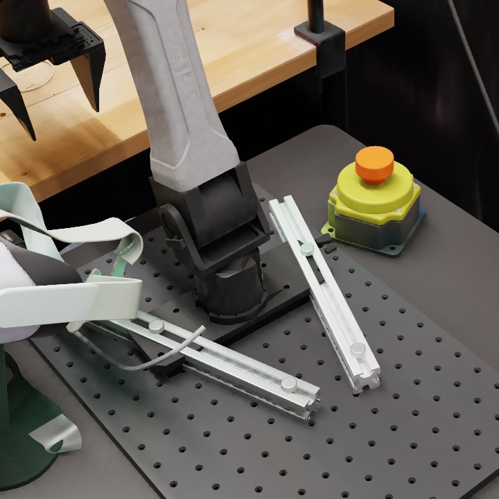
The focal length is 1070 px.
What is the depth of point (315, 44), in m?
1.39
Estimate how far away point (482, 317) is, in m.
1.04
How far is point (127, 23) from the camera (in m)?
0.86
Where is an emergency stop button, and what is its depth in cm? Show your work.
Position in the image: (361, 202)
Endpoints: (356, 248), (398, 162)
Size in pixels = √((398 − 356)² + (248 − 162)²) = 96 px
Physical size ≈ 10.0 cm
Distance from the camera = focal length × physical size / size in pixels = 1070 × 10.0 / 96 = 111.5 cm
